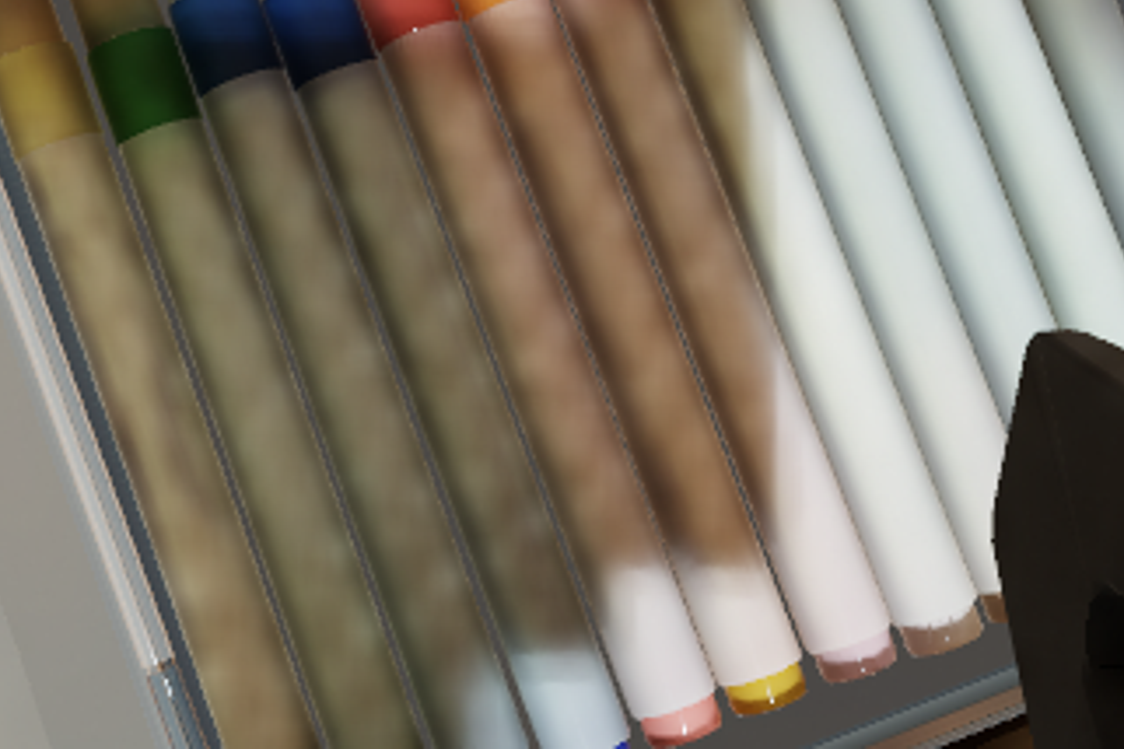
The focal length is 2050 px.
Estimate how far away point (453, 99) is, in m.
0.24
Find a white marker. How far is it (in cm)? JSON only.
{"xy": [562, 456], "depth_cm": 23.9}
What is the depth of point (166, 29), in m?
0.24
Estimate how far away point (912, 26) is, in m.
0.25
